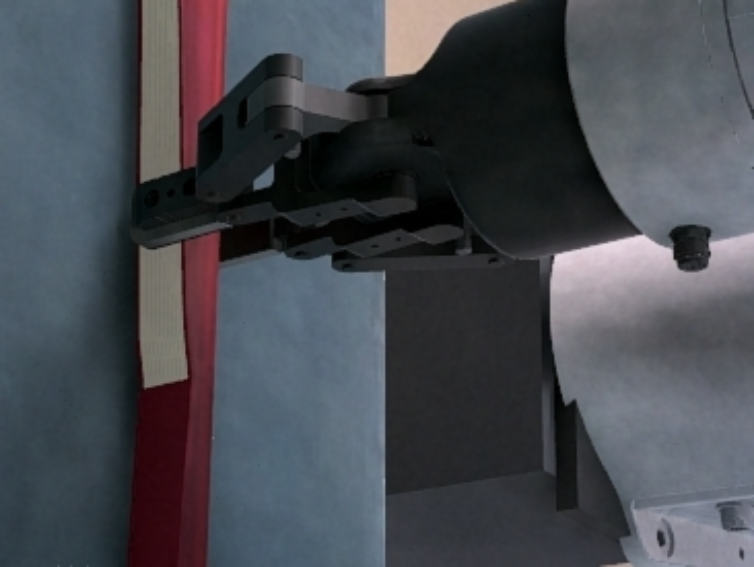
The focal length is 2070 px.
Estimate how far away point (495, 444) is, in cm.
88.7
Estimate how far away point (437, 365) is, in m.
0.923
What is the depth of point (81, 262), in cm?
66.6
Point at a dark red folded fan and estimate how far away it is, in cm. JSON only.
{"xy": [169, 60], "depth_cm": 70.4}
